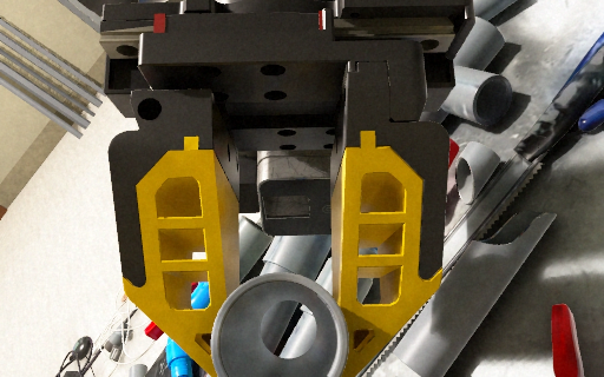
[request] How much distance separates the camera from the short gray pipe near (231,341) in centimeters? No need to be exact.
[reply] 12 cm
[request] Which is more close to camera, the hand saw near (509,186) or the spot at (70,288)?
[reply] the hand saw near (509,186)
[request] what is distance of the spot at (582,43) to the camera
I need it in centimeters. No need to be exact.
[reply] 34 cm
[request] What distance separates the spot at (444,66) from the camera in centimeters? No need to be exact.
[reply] 16 cm
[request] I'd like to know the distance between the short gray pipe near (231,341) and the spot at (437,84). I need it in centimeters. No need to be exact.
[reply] 9 cm
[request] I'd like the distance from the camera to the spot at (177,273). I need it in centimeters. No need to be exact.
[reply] 14 cm
